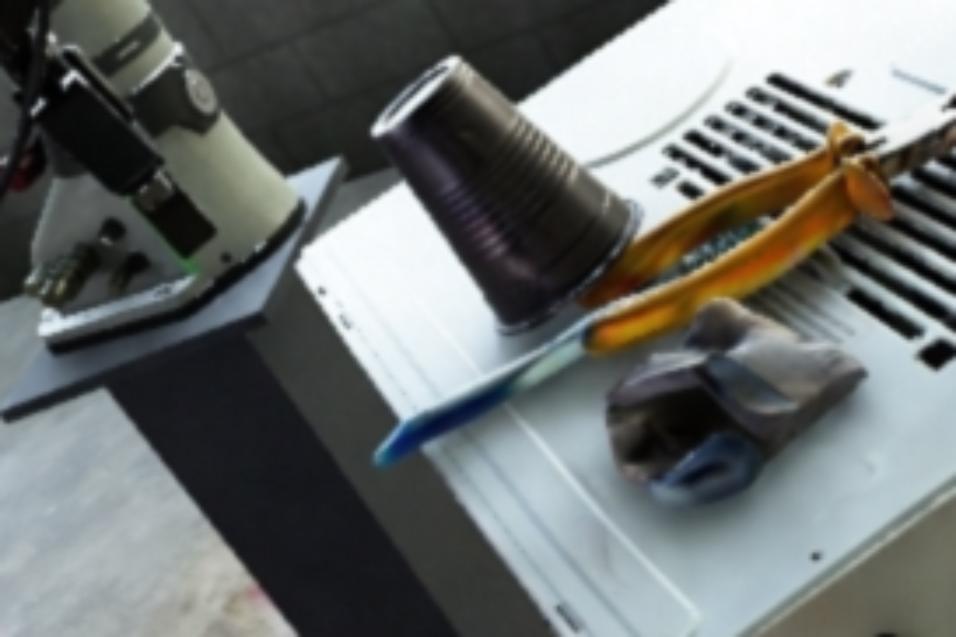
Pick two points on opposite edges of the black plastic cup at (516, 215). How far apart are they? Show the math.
Physical size ≈ 11.3 cm
Edge pixels: (399, 98), (591, 290)
Size in pixels = √((591 − 399)² + (290 − 98)²) = 272 px
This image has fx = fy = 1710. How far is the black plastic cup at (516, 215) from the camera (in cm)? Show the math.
Depth = focal length × physical size / size in pixels = 1710 × 11.3 / 272 = 71.0 cm
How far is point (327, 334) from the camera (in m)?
1.362
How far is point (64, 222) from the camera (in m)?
1.242
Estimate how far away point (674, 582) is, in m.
0.540
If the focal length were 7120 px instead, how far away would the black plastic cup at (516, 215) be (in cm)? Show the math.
Depth = focal length × physical size / size in pixels = 7120 × 11.3 / 272 = 295.8 cm
